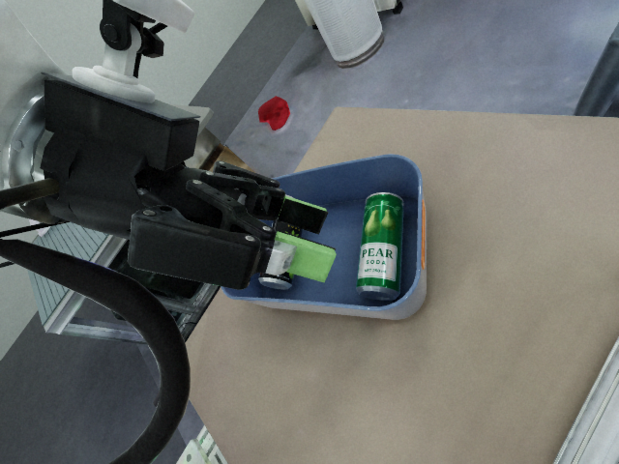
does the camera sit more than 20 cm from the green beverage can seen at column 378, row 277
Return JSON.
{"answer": true}
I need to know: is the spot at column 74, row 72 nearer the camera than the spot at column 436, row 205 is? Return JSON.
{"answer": true}
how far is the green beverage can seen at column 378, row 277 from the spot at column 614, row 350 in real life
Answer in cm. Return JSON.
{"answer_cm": 19.4}
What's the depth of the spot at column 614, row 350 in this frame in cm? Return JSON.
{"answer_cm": 22.0}
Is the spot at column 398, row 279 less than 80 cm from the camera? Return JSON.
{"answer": true}
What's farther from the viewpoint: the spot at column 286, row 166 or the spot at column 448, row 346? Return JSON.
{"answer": "spot at column 286, row 166"}
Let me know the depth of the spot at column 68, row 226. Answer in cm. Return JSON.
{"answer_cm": 158.4}
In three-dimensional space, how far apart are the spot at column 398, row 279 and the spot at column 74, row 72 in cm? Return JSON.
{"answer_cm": 32.4}
